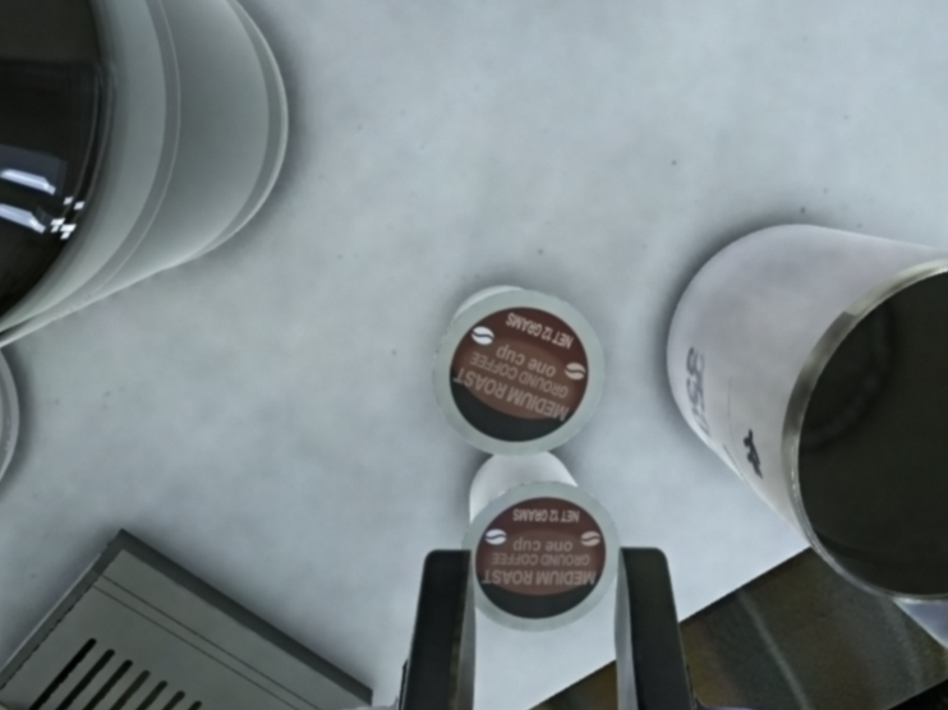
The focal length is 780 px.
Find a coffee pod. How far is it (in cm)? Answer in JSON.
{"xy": [518, 386], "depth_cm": 22.4}
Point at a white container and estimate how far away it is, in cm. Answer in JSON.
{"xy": [898, 363], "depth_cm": 28.0}
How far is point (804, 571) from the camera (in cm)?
37.6
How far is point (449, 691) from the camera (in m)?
0.100
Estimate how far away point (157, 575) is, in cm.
24.1
